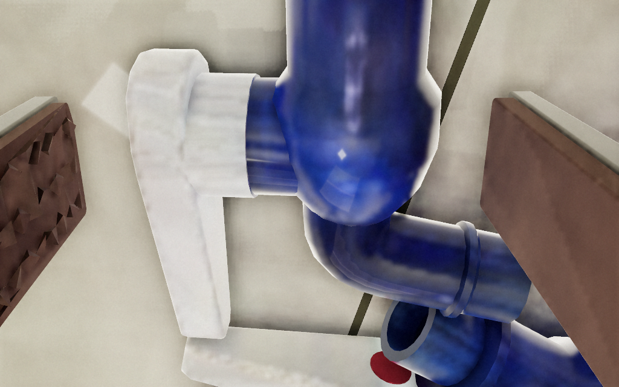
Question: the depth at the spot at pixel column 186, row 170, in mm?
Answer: It's about 95 millimetres away.

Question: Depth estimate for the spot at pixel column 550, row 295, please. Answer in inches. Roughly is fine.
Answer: The camera is 3 inches from the spot at pixel column 550, row 295.

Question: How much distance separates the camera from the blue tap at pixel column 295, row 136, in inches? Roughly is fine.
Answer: It's roughly 4 inches from the lens.

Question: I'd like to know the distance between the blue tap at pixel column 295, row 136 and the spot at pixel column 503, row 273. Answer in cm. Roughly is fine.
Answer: That's roughly 5 centimetres.

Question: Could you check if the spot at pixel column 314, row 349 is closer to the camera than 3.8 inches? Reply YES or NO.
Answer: NO

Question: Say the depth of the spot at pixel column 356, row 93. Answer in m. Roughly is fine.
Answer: Around 0.08 metres.

